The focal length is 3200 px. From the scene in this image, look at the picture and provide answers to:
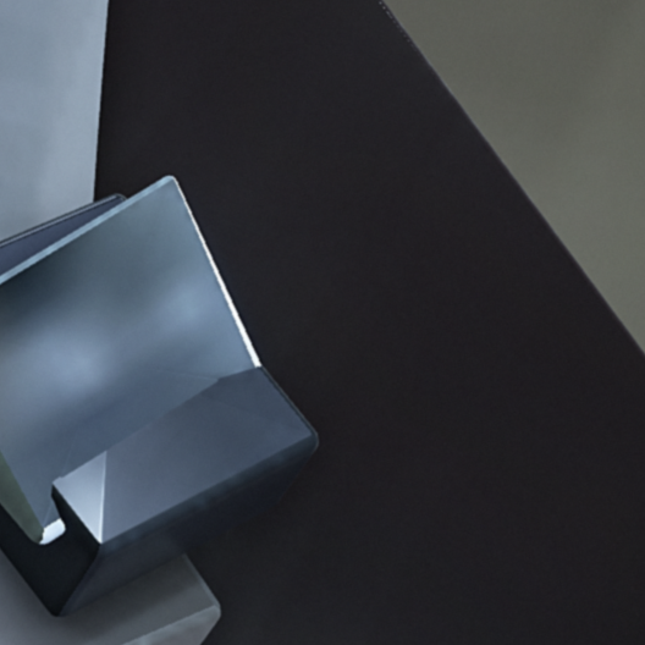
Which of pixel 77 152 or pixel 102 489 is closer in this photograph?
pixel 102 489

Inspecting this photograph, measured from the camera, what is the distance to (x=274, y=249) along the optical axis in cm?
45.1

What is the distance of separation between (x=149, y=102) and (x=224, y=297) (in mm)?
76

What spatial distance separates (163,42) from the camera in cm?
46.7

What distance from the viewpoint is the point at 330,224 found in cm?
45.8

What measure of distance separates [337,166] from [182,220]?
0.083 meters

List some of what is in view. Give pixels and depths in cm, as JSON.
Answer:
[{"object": "small angular block", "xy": [4, 352], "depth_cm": 36.8}]

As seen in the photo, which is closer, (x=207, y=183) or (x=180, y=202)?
(x=180, y=202)

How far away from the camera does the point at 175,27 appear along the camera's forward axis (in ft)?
1.541

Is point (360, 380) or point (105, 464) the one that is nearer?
point (105, 464)

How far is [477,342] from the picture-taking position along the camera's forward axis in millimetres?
456

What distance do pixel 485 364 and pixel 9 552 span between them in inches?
3.98

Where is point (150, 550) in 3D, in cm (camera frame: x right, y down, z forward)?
(-2.0, 2.7, 37.5)

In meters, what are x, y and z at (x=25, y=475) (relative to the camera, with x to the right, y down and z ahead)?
(-0.034, 0.017, 0.365)

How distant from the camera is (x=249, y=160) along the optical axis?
1.507 ft

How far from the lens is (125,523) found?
36.8 cm

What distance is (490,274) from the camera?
18.33 inches

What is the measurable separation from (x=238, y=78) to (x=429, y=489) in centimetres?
7.2
